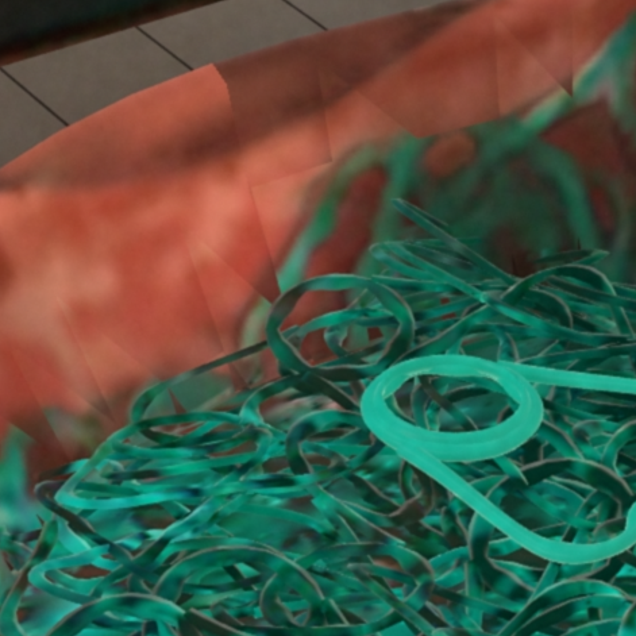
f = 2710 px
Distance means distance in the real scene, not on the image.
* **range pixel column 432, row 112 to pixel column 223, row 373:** 8cm.
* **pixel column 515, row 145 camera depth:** 65cm.
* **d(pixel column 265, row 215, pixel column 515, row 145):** 6cm.
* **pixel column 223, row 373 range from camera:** 63cm.
